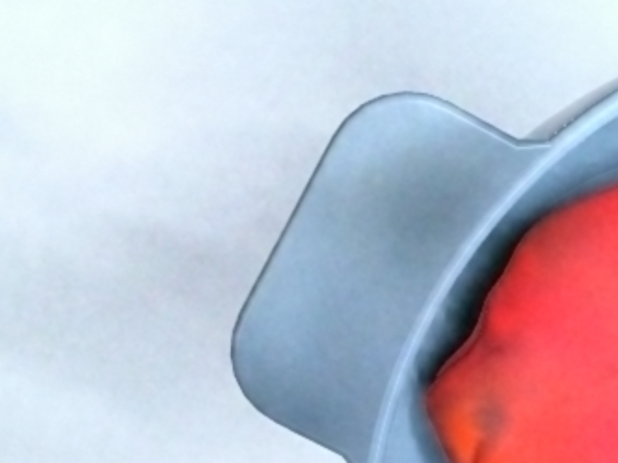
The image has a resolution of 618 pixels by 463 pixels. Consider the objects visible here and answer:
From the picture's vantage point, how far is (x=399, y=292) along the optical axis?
0.114 m

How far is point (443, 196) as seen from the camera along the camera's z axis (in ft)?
0.370

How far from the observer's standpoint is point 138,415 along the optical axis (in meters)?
0.268

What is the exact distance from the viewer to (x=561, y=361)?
0.151m

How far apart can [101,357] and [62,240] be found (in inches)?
1.26

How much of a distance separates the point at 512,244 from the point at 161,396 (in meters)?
0.131

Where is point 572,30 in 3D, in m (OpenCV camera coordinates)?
(0.064, -0.049, 0.252)

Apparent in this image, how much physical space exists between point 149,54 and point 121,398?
0.289 feet

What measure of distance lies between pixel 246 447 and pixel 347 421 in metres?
0.161

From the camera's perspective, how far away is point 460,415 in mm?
151

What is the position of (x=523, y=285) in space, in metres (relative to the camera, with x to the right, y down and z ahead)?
(0.032, 0.008, 0.152)

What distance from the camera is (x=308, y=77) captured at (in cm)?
25.1

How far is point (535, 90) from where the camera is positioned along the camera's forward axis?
255mm

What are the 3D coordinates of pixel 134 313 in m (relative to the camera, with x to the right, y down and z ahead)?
(-0.044, 0.021, 0.261)

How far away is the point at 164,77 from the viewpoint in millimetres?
249

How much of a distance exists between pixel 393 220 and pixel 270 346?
19mm

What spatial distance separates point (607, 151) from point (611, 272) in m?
0.021

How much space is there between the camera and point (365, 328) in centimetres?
11.4
